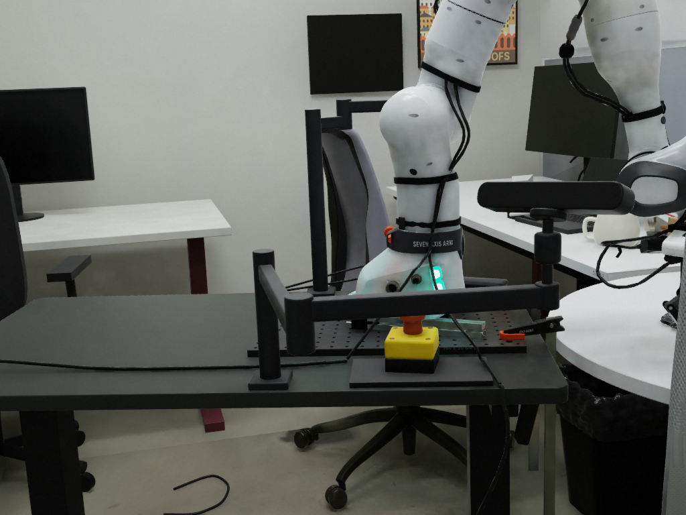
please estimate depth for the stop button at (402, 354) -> approx. 1.29 m
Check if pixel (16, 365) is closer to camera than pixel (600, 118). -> yes
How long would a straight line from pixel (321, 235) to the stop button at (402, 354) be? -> approx. 0.53 m
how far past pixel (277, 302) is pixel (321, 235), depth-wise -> approx. 0.73 m
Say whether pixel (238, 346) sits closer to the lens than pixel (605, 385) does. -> yes
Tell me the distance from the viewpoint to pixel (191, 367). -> approx. 1.36 m
